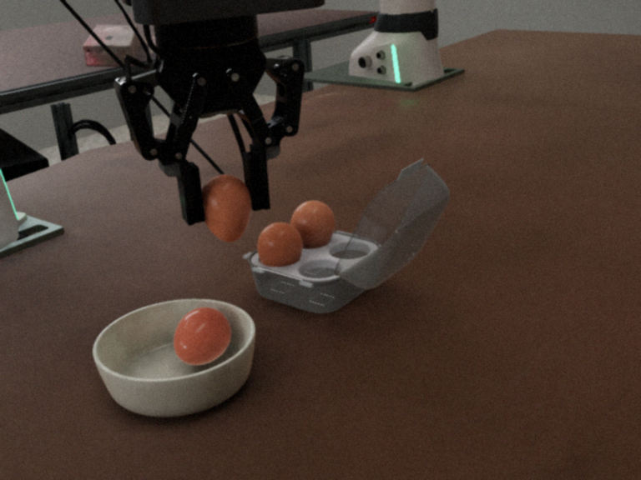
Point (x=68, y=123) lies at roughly 1644 millimeters from the camera.
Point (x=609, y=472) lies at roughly 458 millimeters from the camera.
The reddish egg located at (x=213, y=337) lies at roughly 571 millimeters from the camera.
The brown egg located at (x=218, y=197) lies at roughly 581 millimeters from the camera.
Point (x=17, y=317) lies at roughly 686 millimeters from the camera.
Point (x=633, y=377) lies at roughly 547 millimeters from the camera.
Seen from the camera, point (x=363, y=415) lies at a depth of 524 millimeters.
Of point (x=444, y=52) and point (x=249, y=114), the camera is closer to point (x=249, y=114).
